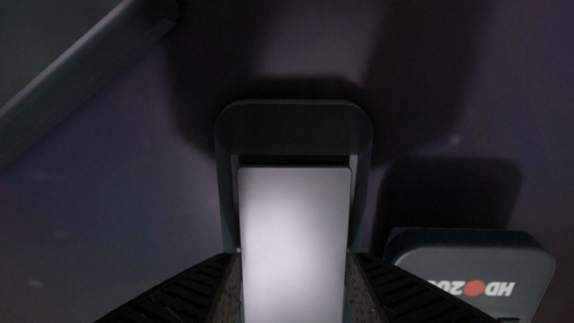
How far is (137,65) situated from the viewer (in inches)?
4.03

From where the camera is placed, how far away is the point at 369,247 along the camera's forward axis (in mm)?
128

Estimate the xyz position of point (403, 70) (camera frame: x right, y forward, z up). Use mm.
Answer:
(35, 103, 28)

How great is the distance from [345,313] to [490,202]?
6.5cm

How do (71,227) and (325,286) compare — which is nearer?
(325,286)

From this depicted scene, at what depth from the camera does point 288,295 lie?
94mm

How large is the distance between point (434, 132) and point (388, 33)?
36 mm

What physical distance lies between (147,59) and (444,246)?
0.333 ft

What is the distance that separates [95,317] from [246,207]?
0.10 metres

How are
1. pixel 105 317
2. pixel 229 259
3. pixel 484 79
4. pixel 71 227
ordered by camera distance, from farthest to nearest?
pixel 71 227 > pixel 484 79 > pixel 229 259 > pixel 105 317

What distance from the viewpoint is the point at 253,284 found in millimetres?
93

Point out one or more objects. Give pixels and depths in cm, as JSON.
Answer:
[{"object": "grey rectangular slab", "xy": [275, 245], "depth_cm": 8.9}]

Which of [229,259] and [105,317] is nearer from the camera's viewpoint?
[105,317]

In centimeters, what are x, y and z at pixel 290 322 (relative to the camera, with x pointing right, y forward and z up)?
(0.1, 9.7, -4.6)

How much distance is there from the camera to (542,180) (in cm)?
11.7

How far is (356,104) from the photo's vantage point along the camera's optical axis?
0.350ft

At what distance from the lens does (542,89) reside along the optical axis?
10.5cm

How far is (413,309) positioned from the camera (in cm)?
6.4
